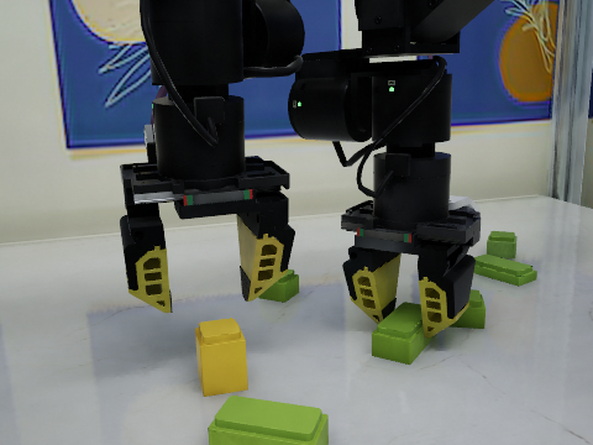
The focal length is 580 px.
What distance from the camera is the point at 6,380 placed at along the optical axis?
1.409 ft

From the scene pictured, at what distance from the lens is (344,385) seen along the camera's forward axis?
1.355 feet

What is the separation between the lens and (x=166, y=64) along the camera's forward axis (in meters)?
0.333

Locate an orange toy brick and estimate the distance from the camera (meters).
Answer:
(222,366), 0.399 meters

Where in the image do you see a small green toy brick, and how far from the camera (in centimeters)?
(503, 250), 68.4 centimeters

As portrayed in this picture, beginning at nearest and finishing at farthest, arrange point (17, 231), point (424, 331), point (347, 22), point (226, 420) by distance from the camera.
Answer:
1. point (226, 420)
2. point (424, 331)
3. point (17, 231)
4. point (347, 22)

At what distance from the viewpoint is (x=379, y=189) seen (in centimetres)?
41.2

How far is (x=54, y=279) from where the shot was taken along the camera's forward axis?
65.3 cm

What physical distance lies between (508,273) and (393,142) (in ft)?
0.862

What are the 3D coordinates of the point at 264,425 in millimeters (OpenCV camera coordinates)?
(-18, 113, 323)

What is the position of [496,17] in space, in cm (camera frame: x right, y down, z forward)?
(32.3, -33.2, 95.5)

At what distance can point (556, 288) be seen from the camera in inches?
23.09

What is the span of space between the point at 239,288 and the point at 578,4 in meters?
0.754

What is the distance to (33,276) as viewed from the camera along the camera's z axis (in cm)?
66.8

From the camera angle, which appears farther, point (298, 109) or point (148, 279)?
point (298, 109)

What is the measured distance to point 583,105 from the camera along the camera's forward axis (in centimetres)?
98.9

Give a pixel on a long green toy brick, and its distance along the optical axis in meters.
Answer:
(398, 336), 0.441 meters

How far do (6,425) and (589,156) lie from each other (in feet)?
3.110

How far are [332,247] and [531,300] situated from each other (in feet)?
0.861

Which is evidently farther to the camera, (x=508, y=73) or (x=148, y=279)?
(x=508, y=73)
